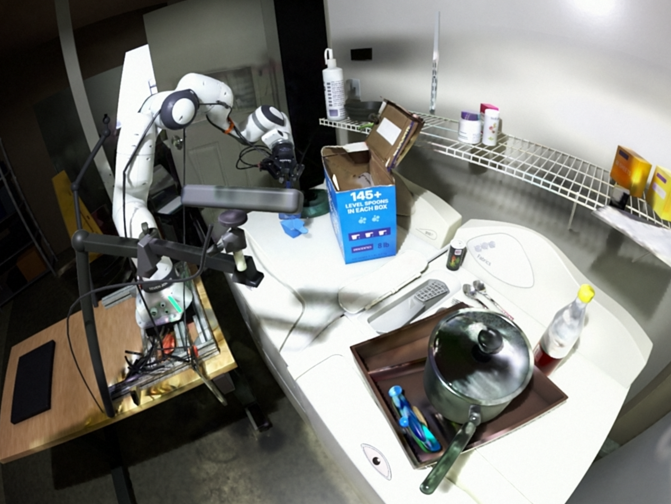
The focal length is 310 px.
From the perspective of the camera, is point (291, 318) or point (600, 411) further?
point (291, 318)

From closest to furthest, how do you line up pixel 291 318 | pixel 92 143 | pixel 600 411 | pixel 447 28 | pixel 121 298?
1. pixel 600 411
2. pixel 291 318
3. pixel 447 28
4. pixel 121 298
5. pixel 92 143

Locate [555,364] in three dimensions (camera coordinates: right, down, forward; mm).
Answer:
(466, 238, 506)

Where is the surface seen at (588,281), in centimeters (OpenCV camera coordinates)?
(63.7, 7.5, 59.0)

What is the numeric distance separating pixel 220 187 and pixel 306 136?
2346 millimetres

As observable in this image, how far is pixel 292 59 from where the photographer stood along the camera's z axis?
2.090 metres

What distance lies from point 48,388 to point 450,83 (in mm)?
1923

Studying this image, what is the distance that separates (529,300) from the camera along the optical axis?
2.274 ft

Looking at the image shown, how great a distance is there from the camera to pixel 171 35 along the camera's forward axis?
1.628 m

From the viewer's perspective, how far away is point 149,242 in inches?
18.61

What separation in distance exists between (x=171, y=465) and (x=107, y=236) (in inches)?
55.87

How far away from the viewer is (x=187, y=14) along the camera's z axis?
1.564 metres

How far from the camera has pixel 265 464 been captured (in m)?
1.234

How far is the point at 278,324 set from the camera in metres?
0.835

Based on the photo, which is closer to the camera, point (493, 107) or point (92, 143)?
point (493, 107)

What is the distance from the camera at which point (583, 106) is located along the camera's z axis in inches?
27.49

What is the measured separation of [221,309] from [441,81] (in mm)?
1970
